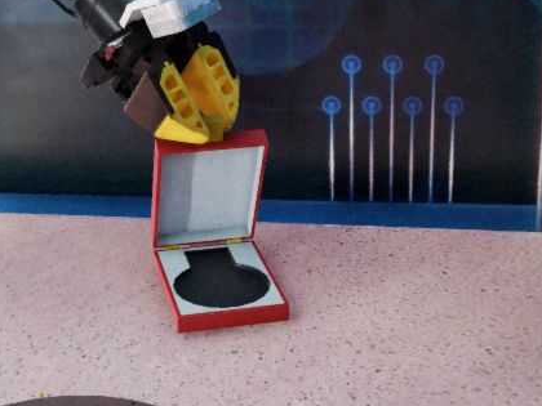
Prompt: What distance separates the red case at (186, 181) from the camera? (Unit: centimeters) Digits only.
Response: 90.6

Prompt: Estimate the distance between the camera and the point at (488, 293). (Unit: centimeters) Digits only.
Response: 89.9

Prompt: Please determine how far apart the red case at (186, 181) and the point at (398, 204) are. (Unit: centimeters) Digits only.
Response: 25.7

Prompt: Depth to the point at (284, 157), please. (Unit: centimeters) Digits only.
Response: 107.2

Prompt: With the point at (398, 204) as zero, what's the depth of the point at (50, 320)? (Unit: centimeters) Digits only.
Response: -20.7

